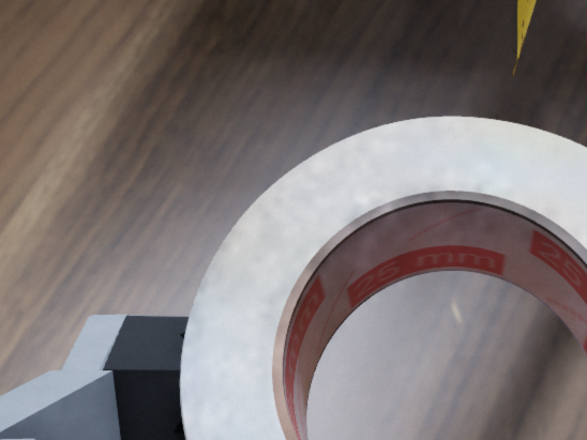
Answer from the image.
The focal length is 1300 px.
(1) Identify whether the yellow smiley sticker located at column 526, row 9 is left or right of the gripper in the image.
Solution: right
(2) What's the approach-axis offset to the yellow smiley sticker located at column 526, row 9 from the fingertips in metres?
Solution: 0.04
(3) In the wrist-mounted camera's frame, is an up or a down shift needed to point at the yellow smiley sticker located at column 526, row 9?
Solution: up
